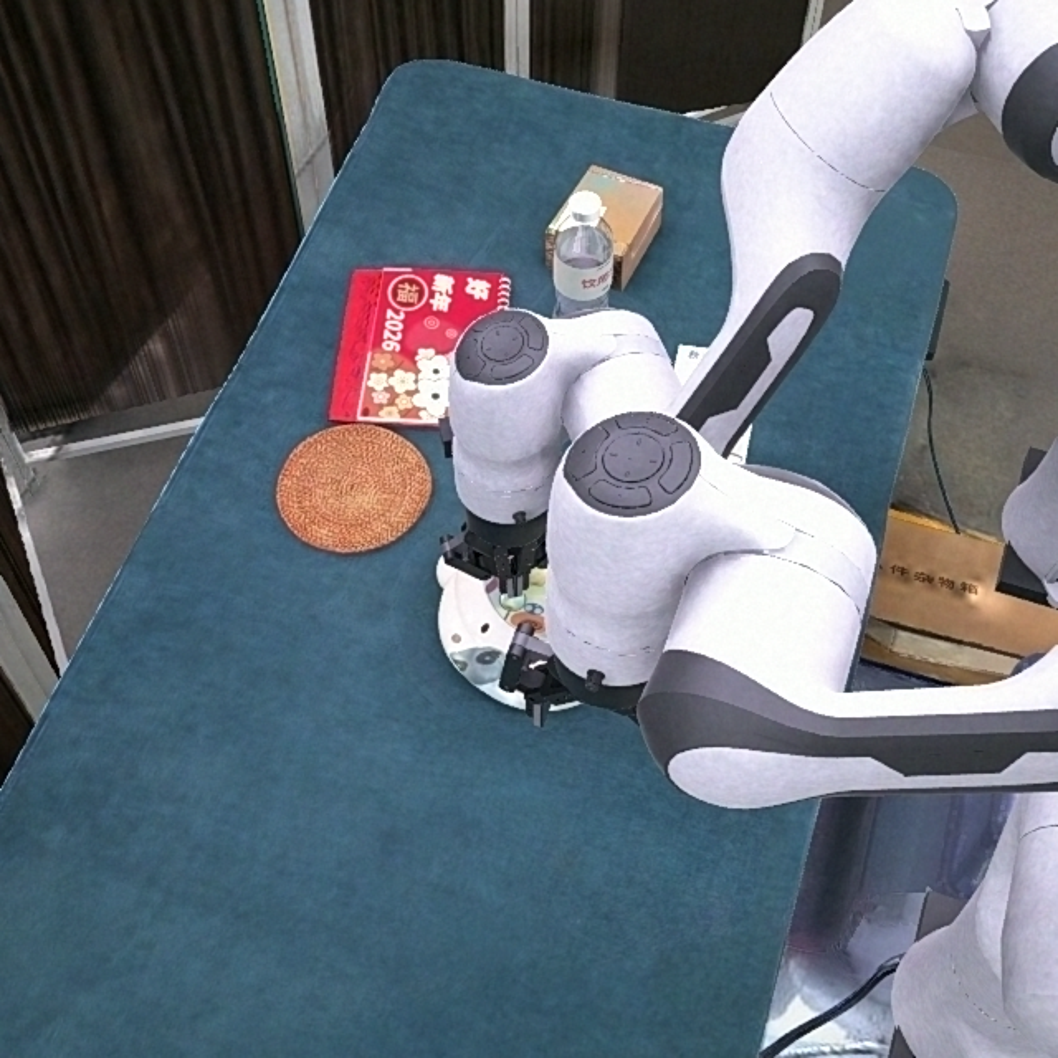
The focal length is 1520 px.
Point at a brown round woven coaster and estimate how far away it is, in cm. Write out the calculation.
Position in the image: (352, 480)
Opposite edges: (276, 487), (431, 487)
Size in pixels = 431 - 276 = 155 px
True size ≈ 15.8 cm
Distance = focal length · true size / size in pixels = 1520 · 15.8 / 155 = 154.9 cm
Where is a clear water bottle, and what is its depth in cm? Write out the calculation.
Position in the image: (574, 271)
Opposite edges: (554, 266), (613, 268)
Size in pixels = √((613 - 554)² + (268 - 266)²) = 59 px
True size ≈ 5.9 cm
Distance = focal length · true size / size in pixels = 1520 · 5.9 / 59 = 152.0 cm
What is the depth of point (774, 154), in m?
1.02
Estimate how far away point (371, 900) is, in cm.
131.9
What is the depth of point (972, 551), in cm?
189.4
